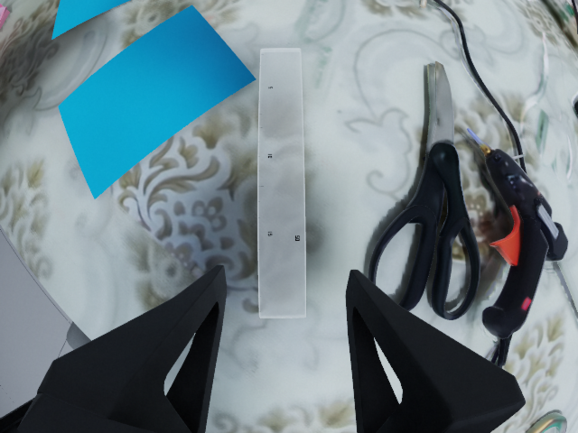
How far would the fingers have to move in a straight line to touch the black power cord seen at (464, 41), in cm? Answer in JSON. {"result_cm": 24.8}
Where do I need to move, side to side and up and down, to be pointing at the black scissors seen at (446, 161), in cm? Answer in JSON. Positive means right and down. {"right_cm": 10.7, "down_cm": -2.1}
the spot at pixel (504, 316) or the spot at pixel (97, 111) closer to fingers
Answer in JSON. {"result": "spot at pixel (504, 316)"}
pointing at the blue paper sheet seen at (135, 94): required horizontal and vertical move
In cm, please. Answer in JSON. Count right and down as positive. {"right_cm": -12.0, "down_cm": -6.3}
lateral delta fingertips to the spot at pixel (537, 213)
In cm, please. Answer in JSON. Positive means right. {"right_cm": 18.3}
How far forward along the gripper's pointing direction does the black scissors seen at (446, 161) sit relative to the gripper's fingertips, in cm? Answer in JSON. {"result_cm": 9.0}
The blue paper sheet seen at (135, 94): how far in front of the fingers, along the direction the hand points, in cm? Answer in JSON. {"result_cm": 12.7}
